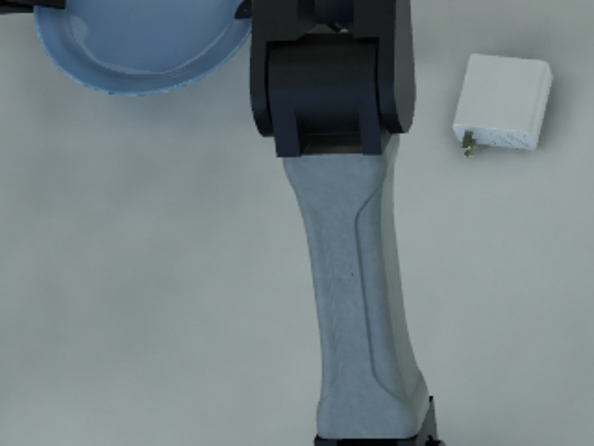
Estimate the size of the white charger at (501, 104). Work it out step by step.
True size ≈ 6.6 cm
Opposite edges: (492, 146), (512, 57)
Size in pixels = sqrt((512 - 492)^2 + (146 - 57)^2) = 91 px
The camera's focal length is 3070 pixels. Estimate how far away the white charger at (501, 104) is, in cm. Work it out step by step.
Distance = focal length * true size / size in pixels = 3070 * 6.6 / 91 = 222.7 cm
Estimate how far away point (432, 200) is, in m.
2.22
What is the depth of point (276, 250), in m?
2.23
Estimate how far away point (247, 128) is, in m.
2.29
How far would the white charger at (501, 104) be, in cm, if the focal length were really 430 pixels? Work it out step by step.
Distance = focal length * true size / size in pixels = 430 * 6.6 / 91 = 31.2 cm
